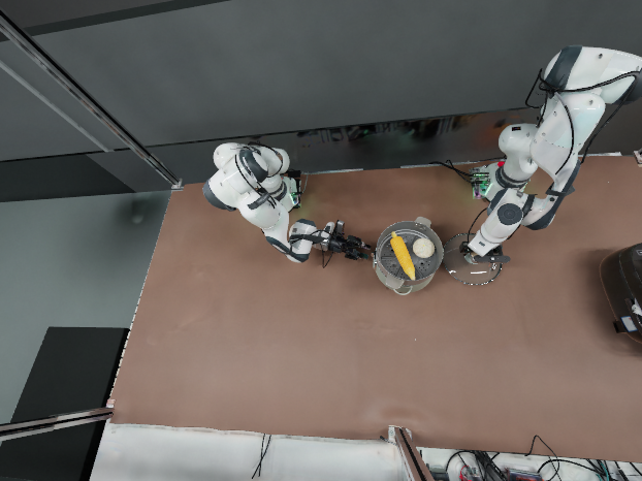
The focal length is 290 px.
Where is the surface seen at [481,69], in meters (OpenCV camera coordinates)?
(0.869, -0.924, 1.541)

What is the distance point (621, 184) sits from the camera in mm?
1267

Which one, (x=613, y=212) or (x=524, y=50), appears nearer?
(x=613, y=212)

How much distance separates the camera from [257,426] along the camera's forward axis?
112.2 cm

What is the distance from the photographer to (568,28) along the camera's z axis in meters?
1.342

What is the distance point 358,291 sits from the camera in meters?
1.267

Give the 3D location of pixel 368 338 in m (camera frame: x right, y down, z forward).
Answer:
(0.198, 0.402, 1.184)

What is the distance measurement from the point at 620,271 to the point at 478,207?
0.528 meters

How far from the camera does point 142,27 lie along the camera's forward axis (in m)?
1.394

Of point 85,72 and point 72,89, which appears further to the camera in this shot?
point 85,72

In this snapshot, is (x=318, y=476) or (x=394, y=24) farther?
(x=394, y=24)

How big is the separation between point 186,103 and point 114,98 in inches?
17.32

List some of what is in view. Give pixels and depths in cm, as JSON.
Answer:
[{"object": "grey round container", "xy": [417, 229], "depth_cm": 117.4}, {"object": "yellow corn", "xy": [407, 267], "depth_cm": 109.5}]

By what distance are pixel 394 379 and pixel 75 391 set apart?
1.467 meters

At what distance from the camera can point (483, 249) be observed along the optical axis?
1.001 meters

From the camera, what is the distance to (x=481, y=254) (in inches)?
39.47

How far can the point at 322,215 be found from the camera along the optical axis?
1.452 meters

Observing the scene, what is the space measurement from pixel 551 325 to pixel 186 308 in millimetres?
1547
